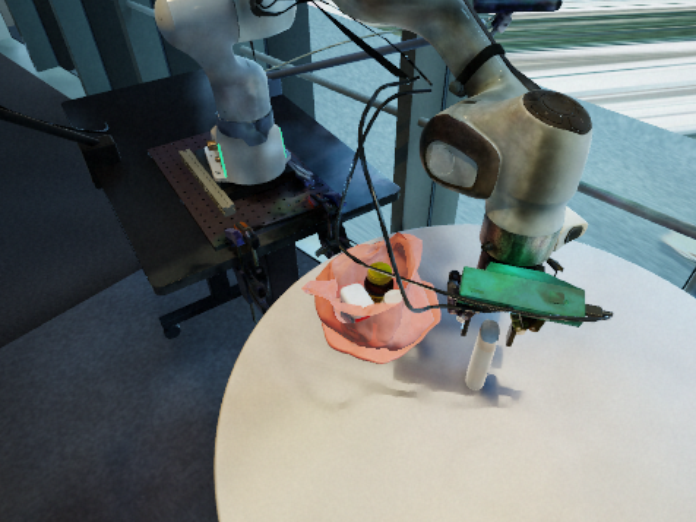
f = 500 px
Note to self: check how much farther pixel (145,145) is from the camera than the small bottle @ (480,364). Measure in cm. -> 61.5 cm.
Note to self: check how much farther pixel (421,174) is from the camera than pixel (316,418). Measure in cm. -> 117.0 cm.
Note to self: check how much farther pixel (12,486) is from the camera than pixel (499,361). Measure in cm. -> 91.9 cm.
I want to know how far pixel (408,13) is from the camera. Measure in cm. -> 57.4 cm.
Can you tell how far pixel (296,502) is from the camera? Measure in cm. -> 64.8 cm.
